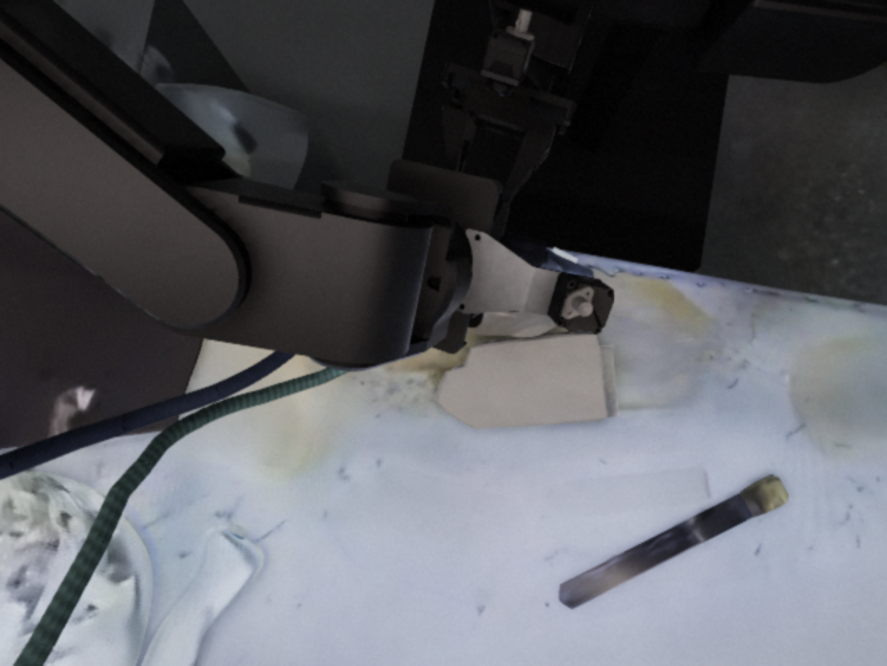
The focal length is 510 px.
check: width of the beige cardboard template < 10 centimeters?
A) No
B) Yes
B) Yes
how long the beige cardboard template in real life
A) 14.8 centimeters
B) 29.8 centimeters
C) 60.1 centimeters
A) 14.8 centimeters
Give me the depth of the beige cardboard template.
A) 46.9 centimeters
B) 32.0 centimeters
A) 46.9 centimeters
I'm wondering how far the white cloth at pixel (201, 601) is from the beige cardboard template at pixel (510, 373).
A) 66.1 centimeters
B) 128.7 centimeters
C) 34.0 centimeters
D) 250.3 centimeters
C) 34.0 centimeters
